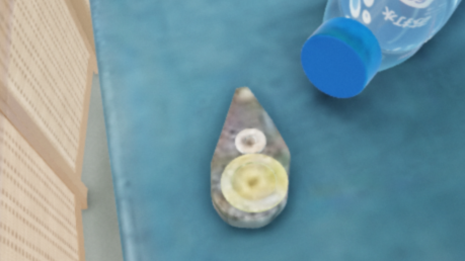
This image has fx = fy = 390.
How far should the jaws open to grab the blue bottle seen at (334, 46) in centimeters? Roughly is fine.
The blue bottle seen at (334, 46): about 4 centimeters.
